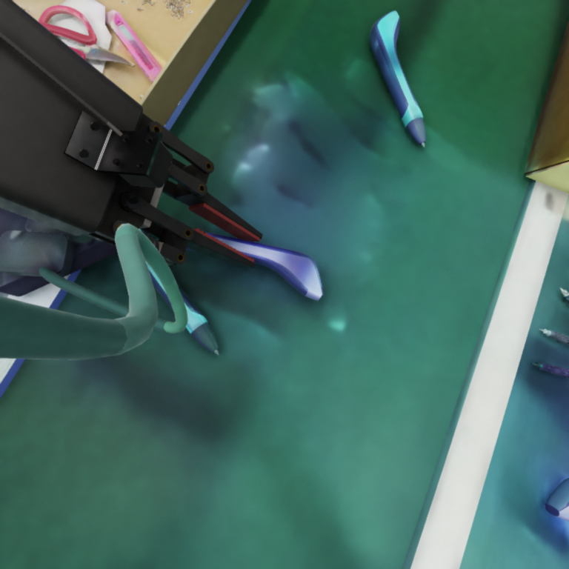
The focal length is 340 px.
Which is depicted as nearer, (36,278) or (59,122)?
(59,122)

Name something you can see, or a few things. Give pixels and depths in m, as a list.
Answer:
- blue pen [413,122]: 0.378 m
- pink utility knife [118,21]: 0.371 m
- red handled scissors [99,51]: 0.358 m

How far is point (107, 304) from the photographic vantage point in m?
0.257

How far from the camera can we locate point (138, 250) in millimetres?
124

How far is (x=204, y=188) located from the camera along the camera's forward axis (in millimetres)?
263

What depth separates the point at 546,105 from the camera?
1.293 ft

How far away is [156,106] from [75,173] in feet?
0.592

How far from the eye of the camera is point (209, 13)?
33.7 cm

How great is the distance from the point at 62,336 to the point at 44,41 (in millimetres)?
204

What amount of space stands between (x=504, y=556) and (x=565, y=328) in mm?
221

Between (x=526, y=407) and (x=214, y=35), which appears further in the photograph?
(x=214, y=35)

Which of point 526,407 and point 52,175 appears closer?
point 52,175

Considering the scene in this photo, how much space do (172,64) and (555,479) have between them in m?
0.529

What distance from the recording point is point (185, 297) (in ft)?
1.049

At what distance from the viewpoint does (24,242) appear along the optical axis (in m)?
0.279

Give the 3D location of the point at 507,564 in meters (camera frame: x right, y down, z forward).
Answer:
(0.195, 0.244, 0.295)

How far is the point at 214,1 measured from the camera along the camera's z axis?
335 mm

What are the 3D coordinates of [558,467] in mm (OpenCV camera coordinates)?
(256, 170, 315)
